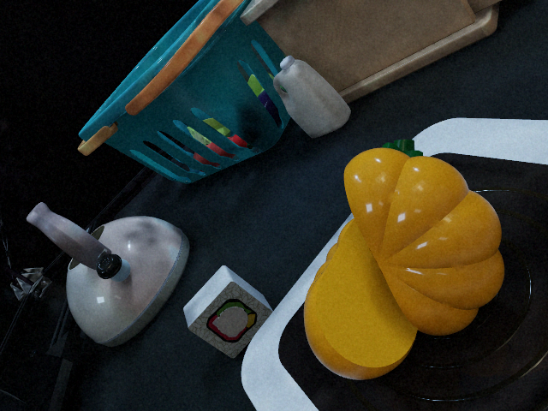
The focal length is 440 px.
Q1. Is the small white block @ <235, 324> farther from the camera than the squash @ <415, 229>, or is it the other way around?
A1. the small white block

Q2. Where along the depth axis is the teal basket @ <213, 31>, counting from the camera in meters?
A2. 0.327 metres

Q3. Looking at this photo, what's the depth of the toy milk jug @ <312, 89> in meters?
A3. 0.334 metres

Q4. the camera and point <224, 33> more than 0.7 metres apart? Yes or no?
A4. no

